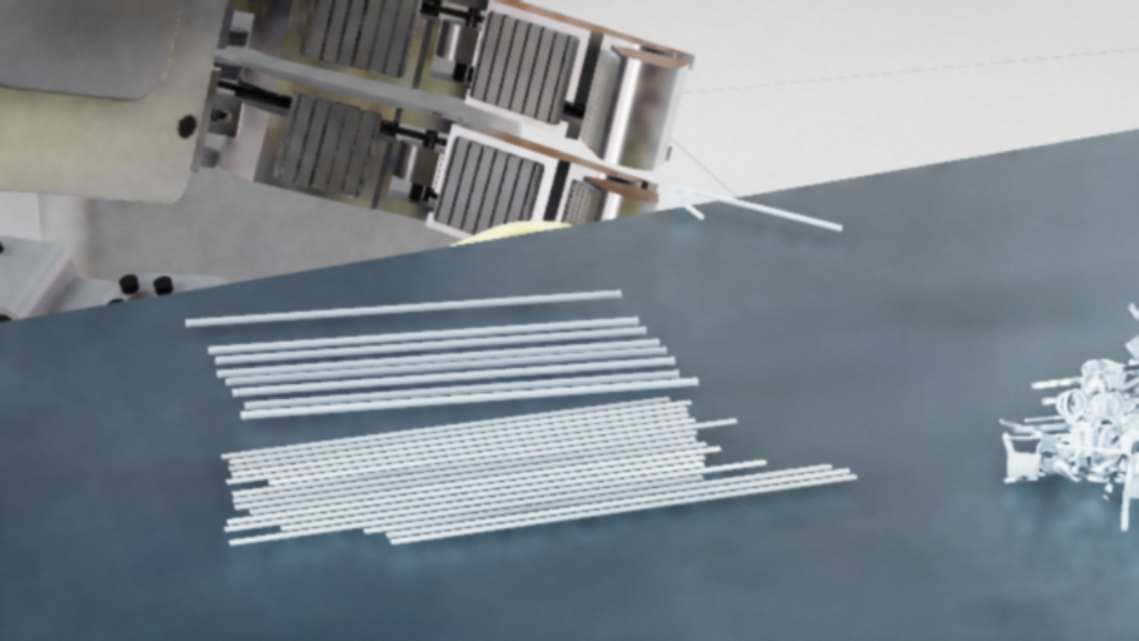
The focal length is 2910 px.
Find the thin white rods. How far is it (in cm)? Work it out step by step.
Position in the image: (365, 398)
Edge pixels: (244, 405), (678, 374)
Apparent span = sqrt((678 - 244)^2 + (405 - 374)^2) = 435 px
Real span: about 7.0 cm
Depth = focal length * real span / apparent span = 2910 * 7.0 / 435 = 46.8 cm
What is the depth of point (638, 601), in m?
0.40
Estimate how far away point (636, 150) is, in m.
0.62
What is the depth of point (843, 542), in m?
0.42
